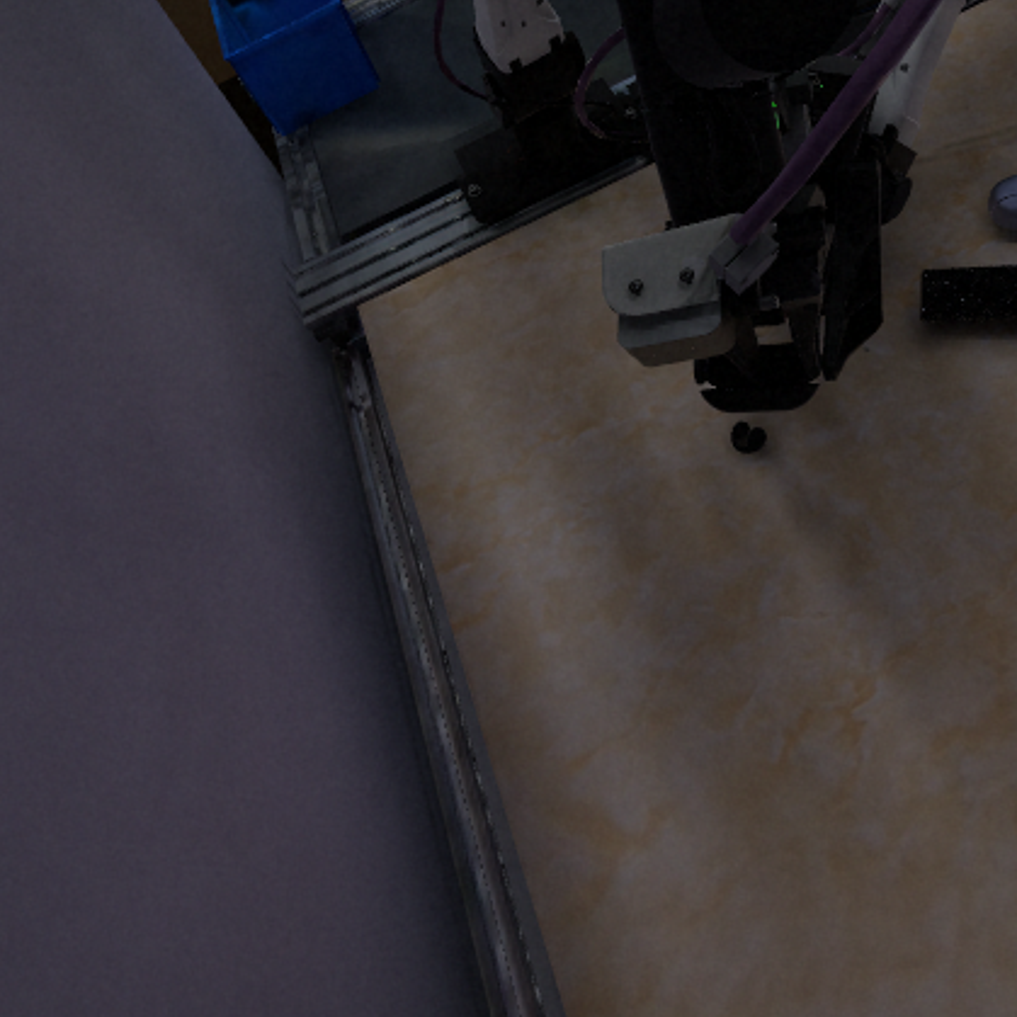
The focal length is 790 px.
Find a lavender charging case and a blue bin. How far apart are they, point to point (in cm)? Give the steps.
Lavender charging case: at (1015, 205), depth ≈ 61.4 cm
Blue bin: at (290, 78), depth ≈ 95.5 cm
Difference across the image ≈ 72.4 cm
Depth difference = 95.5 - 61.4 = 34.1 cm
Straight-line distance = √(difference across the image² + depth difference²) = √(72.4² + 34.1²) = 80.0 cm
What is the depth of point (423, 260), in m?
0.812
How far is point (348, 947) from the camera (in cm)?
39.1
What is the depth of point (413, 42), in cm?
104.2
